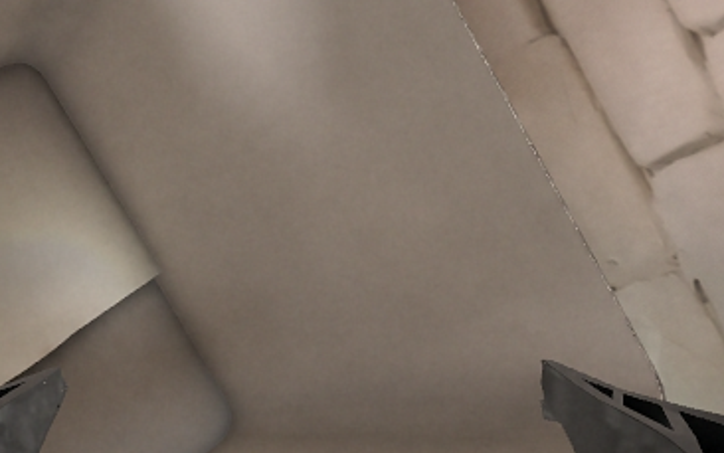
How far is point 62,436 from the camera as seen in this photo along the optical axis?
11.67 inches

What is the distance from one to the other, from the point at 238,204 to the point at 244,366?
9.0 centimetres

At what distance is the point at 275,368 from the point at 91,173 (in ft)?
0.429

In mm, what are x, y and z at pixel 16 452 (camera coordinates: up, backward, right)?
(-32, -95, -49)

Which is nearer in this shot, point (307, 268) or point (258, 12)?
point (258, 12)

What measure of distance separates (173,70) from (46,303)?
4.70 inches

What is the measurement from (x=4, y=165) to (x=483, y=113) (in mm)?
220

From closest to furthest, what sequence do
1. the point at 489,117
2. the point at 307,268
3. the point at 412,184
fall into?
the point at 489,117
the point at 412,184
the point at 307,268

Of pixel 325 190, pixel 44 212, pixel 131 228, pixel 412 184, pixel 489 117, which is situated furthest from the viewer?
pixel 131 228

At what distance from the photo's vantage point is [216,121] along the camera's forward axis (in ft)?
0.893

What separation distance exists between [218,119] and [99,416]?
0.491ft

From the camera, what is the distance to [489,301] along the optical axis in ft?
0.765

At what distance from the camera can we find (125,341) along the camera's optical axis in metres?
0.326

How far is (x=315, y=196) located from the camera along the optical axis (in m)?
0.258

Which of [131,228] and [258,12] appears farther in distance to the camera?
[131,228]

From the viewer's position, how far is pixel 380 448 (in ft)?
0.871

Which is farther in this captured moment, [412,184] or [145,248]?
[145,248]

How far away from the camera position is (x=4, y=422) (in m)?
0.091

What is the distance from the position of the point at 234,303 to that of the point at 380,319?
8.2cm

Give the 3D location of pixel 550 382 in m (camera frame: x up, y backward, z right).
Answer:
(-0.026, -0.117, 0.031)

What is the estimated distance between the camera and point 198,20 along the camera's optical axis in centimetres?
25.6

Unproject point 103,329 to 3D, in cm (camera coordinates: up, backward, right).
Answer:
(-4.9, -32.1, -12.3)

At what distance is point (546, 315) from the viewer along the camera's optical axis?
223 millimetres
